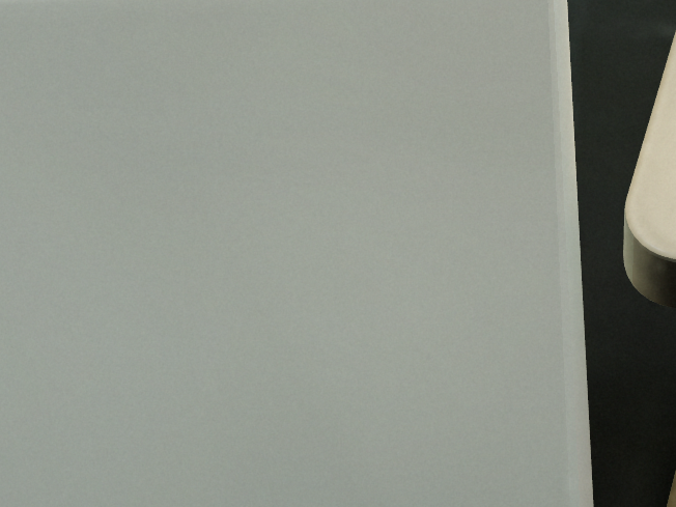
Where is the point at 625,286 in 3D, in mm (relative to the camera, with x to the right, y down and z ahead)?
(39, 5, 640)

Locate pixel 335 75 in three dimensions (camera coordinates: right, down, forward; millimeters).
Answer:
(0, -19, 498)

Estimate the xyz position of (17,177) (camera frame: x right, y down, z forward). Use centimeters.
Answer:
(-3.4, -0.8, 50.1)

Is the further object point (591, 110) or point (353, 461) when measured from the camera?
point (591, 110)

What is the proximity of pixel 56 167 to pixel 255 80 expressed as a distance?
23mm

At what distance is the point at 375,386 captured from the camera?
0.509m

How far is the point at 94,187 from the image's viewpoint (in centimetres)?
50.2

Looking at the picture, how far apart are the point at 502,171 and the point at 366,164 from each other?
1.5cm

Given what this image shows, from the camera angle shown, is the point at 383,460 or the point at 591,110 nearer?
the point at 383,460

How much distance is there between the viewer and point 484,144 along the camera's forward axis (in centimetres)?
50.1

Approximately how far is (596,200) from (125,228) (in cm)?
15.8

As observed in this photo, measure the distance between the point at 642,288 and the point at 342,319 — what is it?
0.033 m

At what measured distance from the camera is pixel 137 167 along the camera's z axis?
0.501 m

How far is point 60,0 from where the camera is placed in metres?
0.496

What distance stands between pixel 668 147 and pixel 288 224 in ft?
0.140

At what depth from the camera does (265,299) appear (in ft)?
1.659

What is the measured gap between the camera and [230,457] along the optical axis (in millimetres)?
511

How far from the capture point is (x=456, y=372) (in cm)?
50.8

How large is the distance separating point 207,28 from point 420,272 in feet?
0.116

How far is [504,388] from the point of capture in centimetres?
50.9
